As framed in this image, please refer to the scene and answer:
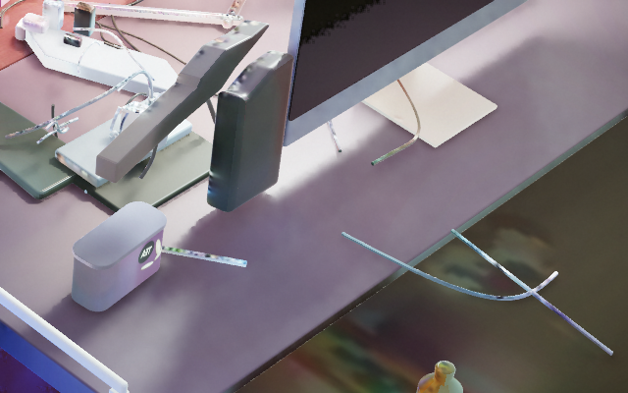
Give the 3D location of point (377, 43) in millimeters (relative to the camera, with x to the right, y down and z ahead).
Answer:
(94, -227, 3279)

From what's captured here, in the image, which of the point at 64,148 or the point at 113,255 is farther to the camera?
the point at 64,148

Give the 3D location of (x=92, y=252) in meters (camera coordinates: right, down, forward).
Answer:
(-0.301, 0.077, 2.988)

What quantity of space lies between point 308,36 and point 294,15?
45mm

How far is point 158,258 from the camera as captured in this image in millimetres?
3092

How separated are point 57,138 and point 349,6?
0.490 metres

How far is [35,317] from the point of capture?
279.8cm

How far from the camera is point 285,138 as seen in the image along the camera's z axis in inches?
126.49

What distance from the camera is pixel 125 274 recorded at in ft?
9.937

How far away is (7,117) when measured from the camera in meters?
3.310

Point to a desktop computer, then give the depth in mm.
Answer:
(343,51), 3213 mm

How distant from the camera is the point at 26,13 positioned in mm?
3545

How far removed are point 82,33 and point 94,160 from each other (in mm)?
317

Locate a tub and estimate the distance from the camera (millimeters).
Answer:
(136,240), 3019 millimeters

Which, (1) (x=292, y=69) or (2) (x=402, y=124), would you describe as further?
(2) (x=402, y=124)

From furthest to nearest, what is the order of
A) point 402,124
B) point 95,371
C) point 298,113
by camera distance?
point 402,124 > point 298,113 > point 95,371

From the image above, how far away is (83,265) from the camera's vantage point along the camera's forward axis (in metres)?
2.986

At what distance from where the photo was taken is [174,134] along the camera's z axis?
129.96 inches

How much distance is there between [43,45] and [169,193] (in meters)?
0.380

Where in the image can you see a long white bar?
[112,377]
